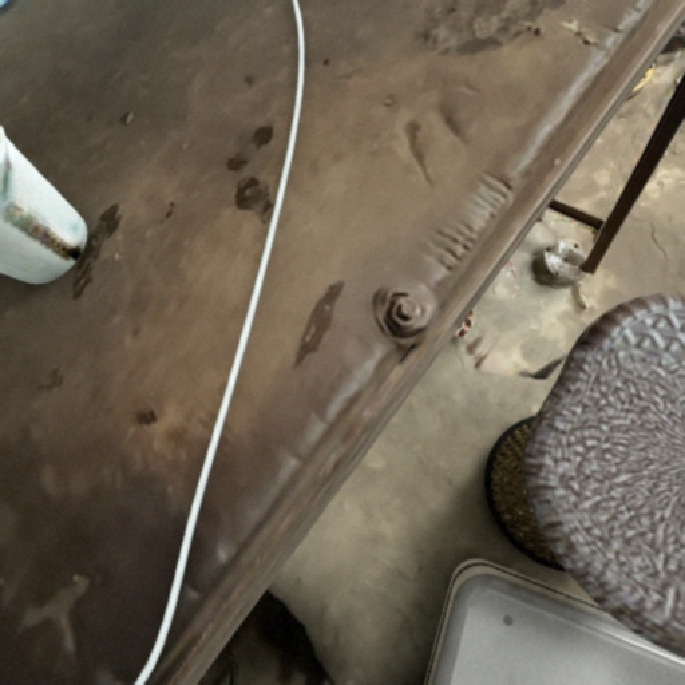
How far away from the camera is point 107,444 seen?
0.15m

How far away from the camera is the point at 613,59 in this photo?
0.552 feet

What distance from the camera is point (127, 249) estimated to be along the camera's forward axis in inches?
7.26

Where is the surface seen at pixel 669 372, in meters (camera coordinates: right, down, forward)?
(0.294, 0.027, 0.399)

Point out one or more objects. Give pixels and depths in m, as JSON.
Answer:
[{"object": "long thin white strand", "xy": [202, 483], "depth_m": 0.140}, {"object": "bolt", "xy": [396, 308], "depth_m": 0.143}]

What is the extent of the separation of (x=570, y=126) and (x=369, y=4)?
0.366ft

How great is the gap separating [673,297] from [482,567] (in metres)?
0.46

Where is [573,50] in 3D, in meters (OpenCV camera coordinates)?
(0.089, -0.113, 0.171)

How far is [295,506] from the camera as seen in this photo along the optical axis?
141mm

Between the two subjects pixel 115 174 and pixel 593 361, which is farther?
pixel 593 361

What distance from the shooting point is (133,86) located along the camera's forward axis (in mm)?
221

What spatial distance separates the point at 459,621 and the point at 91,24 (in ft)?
2.32

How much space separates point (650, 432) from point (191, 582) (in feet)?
1.33

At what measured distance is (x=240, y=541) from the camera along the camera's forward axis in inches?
5.29

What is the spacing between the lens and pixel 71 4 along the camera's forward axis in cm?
25.9

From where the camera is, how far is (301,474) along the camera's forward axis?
13.8 centimetres

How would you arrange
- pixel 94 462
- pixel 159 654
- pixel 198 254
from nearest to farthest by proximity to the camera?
pixel 159 654 < pixel 94 462 < pixel 198 254

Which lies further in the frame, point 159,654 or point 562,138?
point 562,138
